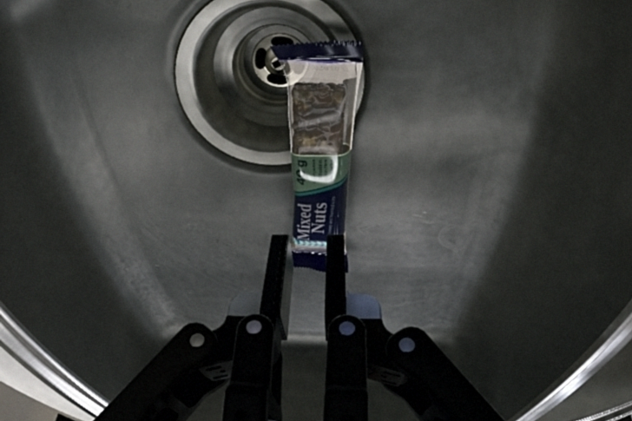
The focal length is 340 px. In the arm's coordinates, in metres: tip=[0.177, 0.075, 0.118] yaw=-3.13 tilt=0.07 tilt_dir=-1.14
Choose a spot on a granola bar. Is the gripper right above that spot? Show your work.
Granola bar: at (331, 111)
Where the gripper would land: (318, 168)
Offset right in the picture ≈ 0.006 m
Offset up in the picture ≈ 0.034 m
Picture right, in the arm's axes = (cos(yaw), sin(yaw)) = (cos(-3.13), sin(-3.13)) = (-1.000, -0.012)
Picture up, in the arm's axes = (-sin(yaw), cos(yaw)) = (0.012, -1.000)
Move = offset right * picture right + offset up * picture up = 0.006 * (-1.000, -0.012) + 0.034 * (0.012, -1.000) = (-0.006, -0.034) m
New position = tip + move = (0.177, 0.075) + (-0.006, -0.034) = (0.171, 0.041) m
Distance to move = sqrt((-0.006)^2 + (-0.034)^2) = 0.035 m
Lined up (within 0.02 m)? 0.035 >= 0.02, so no
